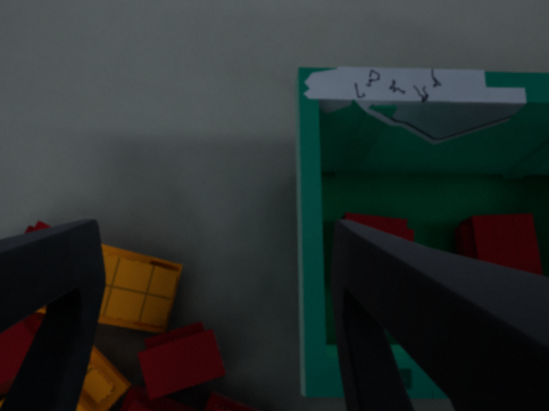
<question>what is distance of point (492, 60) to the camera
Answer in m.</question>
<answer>0.306 meters</answer>
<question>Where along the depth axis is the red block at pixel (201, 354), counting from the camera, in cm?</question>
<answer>22.6 centimeters</answer>
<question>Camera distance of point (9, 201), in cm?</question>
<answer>26.7 centimeters</answer>
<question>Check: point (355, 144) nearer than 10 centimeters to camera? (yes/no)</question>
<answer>no</answer>
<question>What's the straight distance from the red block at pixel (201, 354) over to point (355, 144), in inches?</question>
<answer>4.3 inches</answer>
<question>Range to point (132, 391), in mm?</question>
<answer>232 millimeters</answer>
